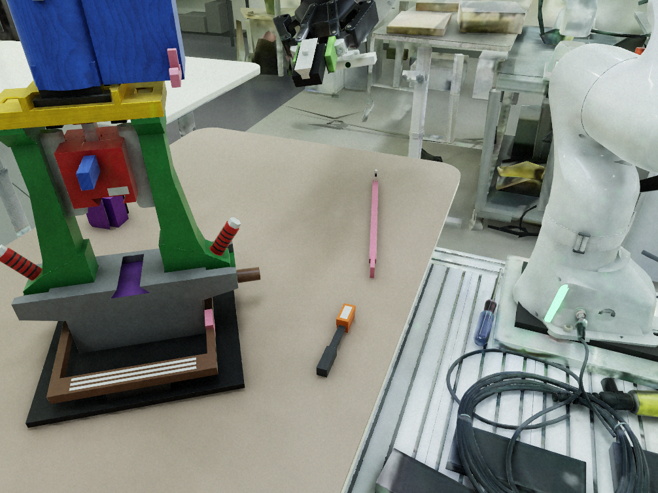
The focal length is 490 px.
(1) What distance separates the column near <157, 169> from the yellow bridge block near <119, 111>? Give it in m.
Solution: I get 0.069 m.
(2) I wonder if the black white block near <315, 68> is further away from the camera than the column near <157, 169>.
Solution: yes
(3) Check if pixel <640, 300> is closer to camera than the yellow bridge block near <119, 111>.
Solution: no
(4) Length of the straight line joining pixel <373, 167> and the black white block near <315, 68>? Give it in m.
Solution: It comes to 0.418 m.
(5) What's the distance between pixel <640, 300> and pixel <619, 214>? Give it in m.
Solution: My estimate is 0.144 m.
